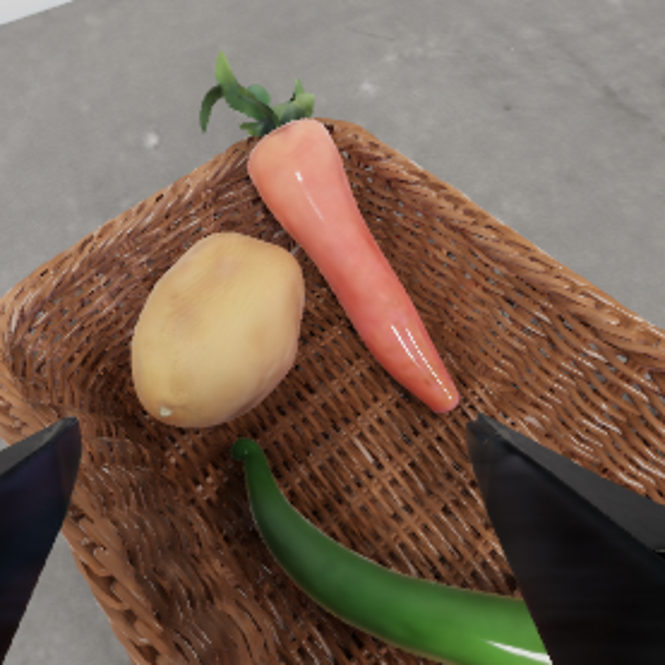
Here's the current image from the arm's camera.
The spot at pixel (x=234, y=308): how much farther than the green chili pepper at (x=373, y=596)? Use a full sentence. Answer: Compared with the green chili pepper at (x=373, y=596), the spot at pixel (x=234, y=308) is farther from the lens by 3.0 cm.
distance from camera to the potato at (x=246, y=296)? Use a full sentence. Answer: From where the picture was taken, the potato at (x=246, y=296) is about 22.0 cm away.
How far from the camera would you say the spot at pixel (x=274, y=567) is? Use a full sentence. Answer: As far as I can tell, the spot at pixel (x=274, y=567) is 22.0 cm from the camera.
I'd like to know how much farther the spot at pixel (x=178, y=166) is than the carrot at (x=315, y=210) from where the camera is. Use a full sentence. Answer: Taking the carrot at (x=315, y=210) as the reference, the spot at pixel (x=178, y=166) is farther away by 11.4 cm.
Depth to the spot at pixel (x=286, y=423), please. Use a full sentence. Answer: Measured from the camera, the spot at pixel (x=286, y=423) is 25.0 cm away.
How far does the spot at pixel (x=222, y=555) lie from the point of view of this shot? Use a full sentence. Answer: Along the camera's viewing axis, the spot at pixel (x=222, y=555) is 22.3 cm out.
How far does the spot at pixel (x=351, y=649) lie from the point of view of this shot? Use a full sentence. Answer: Measured from the camera, the spot at pixel (x=351, y=649) is 20.5 cm away.
